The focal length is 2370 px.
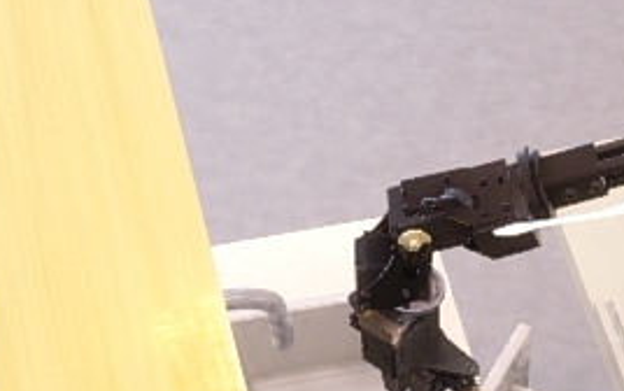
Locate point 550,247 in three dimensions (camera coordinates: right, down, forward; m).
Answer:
(0.287, 0.063, 2.891)

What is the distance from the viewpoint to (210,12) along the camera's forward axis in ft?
10.399

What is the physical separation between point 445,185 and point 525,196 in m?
0.050

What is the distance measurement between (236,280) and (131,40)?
0.432 m

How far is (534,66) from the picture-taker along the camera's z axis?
309.1 centimetres

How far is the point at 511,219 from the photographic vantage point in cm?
135.8

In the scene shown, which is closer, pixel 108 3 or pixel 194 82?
pixel 108 3

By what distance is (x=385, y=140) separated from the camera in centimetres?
301.1

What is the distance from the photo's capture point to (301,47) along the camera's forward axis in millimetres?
3123

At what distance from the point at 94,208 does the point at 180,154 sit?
0.243ft

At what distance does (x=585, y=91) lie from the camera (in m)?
3.059

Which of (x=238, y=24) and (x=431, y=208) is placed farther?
(x=238, y=24)

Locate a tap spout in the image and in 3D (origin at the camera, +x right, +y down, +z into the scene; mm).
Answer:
[268,296], at (-34, 79, 1867)

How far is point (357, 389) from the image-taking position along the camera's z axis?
6.862 ft

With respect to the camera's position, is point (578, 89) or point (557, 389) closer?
point (557, 389)

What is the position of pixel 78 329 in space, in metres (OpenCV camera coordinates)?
(-0.151, 0.087, 1.532)

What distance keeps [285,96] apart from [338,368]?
1.003m

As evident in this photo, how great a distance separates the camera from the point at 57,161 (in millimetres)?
1629
